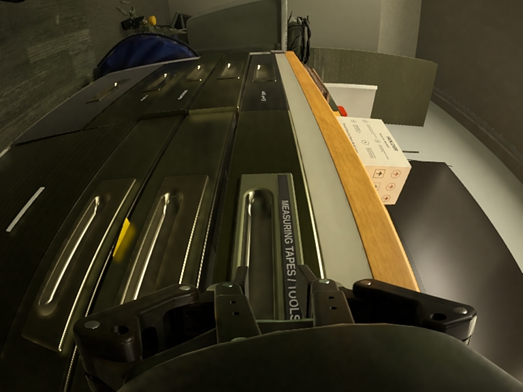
What's the z-distance of the drawer near (x=214, y=94) from the camera in cm? Use a full sentence.
Along the camera's viewing axis, the drawer near (x=214, y=94) is 47.0cm out.
If I want the fingers aimed exactly at the spot at pixel (x=245, y=244), how do I shift them without going forward in cm? Use a full sentence.
Pointing the fingers straight at the spot at pixel (x=245, y=244) calls for a shift of 2.0cm left and 1.1cm up.
Left or right: which way must the jaws travel to line up with the spot at pixel (x=255, y=260)? Use a full sentence.
Aligning the TCP with the spot at pixel (x=255, y=260) requires a shift to the left.
how do i move the hand so it points straight at the drawer near (x=214, y=94), left/right and up/down
In cm, please. Use a full sentence.
The sideways and vertical offset from the gripper's axis to the drawer near (x=214, y=94) is 9.6cm left and 24.8cm up.
